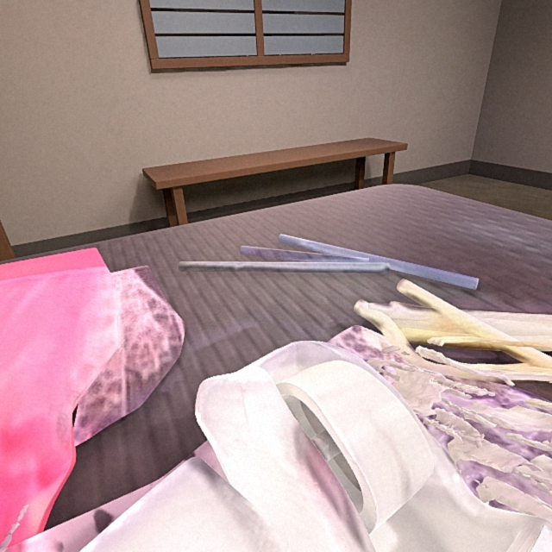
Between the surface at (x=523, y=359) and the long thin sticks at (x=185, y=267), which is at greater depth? the long thin sticks at (x=185, y=267)
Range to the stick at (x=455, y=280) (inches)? 9.5 in
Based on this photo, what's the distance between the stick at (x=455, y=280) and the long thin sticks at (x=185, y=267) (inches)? 7.5 in
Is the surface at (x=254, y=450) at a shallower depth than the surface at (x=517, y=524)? no
